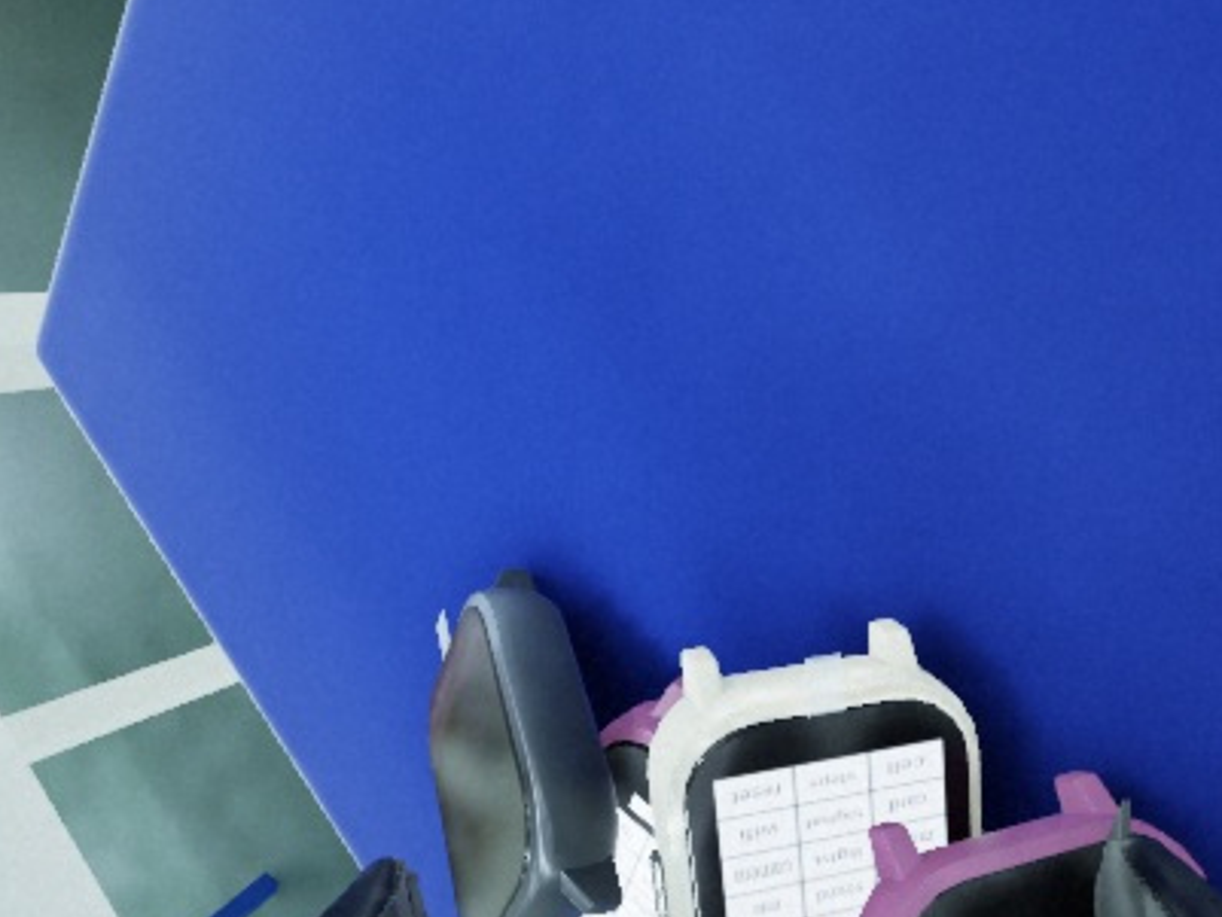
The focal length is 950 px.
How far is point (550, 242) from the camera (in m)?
0.145
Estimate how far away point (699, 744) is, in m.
0.106
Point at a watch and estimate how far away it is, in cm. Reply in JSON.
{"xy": [543, 854], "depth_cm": 12.4}
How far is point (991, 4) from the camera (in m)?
0.104
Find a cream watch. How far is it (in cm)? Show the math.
Pixel: (763, 778)
Edges: (649, 865), (981, 815)
Apparent span = √((981 - 649)² + (865 - 815)²) = 336 px
Actual span ≈ 4.1 cm
Distance = focal length · actual span / apparent span = 950 · 4.1 / 336 = 11.6 cm
